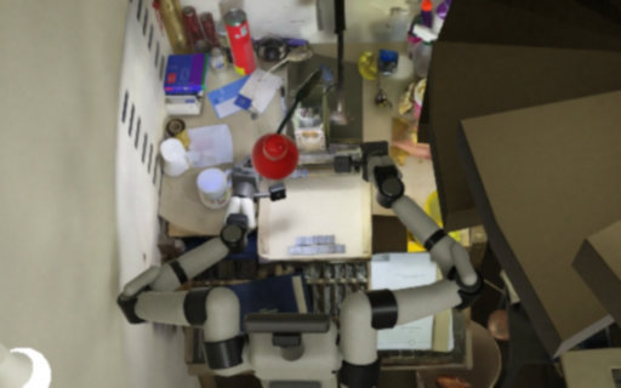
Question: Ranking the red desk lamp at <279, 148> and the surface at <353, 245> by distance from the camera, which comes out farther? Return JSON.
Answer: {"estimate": "surface at <353, 245>"}

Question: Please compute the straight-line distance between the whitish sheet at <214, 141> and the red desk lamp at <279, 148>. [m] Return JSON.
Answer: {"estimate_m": 0.72}

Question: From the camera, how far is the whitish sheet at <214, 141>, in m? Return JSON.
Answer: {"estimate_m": 2.73}

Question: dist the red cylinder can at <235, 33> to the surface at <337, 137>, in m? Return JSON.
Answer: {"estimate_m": 0.44}

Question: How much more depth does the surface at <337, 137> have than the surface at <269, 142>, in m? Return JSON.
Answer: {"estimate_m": 0.62}

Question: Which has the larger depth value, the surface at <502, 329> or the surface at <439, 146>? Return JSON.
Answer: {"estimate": "surface at <502, 329>"}

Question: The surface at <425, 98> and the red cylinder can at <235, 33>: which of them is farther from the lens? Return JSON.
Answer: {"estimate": "red cylinder can at <235, 33>"}

